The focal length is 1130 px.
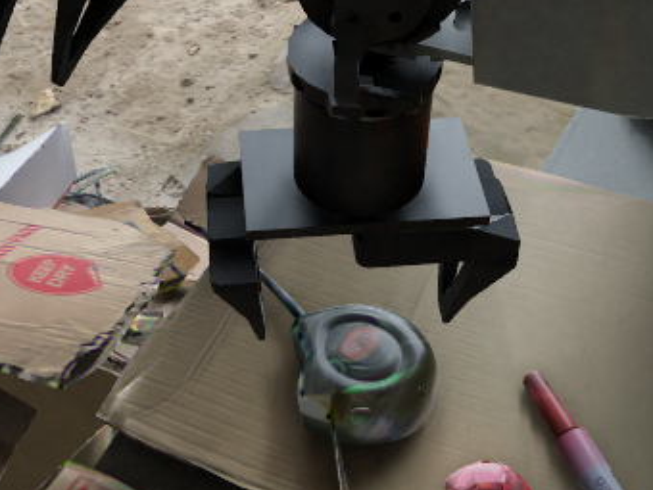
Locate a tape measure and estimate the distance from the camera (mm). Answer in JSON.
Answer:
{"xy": [383, 352], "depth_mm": 612}

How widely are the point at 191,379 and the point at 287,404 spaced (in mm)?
55

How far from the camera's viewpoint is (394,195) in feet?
1.544

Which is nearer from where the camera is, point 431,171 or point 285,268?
point 431,171

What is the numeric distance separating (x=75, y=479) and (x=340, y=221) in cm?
22.4

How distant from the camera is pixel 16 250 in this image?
716mm

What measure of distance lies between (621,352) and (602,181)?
0.421 metres

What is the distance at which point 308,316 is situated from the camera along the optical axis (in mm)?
630

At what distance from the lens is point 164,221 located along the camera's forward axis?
115.8cm

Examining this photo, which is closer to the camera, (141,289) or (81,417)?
(141,289)

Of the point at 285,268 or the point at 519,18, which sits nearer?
the point at 519,18

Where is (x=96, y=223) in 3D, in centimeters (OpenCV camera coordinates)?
(-16.0, -1.5, 77.6)

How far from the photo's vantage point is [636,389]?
2.081ft

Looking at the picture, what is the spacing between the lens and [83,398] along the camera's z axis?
757 millimetres

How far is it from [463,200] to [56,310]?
0.279 meters

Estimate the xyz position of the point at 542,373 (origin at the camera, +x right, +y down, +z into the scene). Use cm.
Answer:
(11.9, 7.1, 64.1)

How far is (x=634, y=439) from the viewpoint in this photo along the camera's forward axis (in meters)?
0.611

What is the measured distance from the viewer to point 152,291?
2.255ft
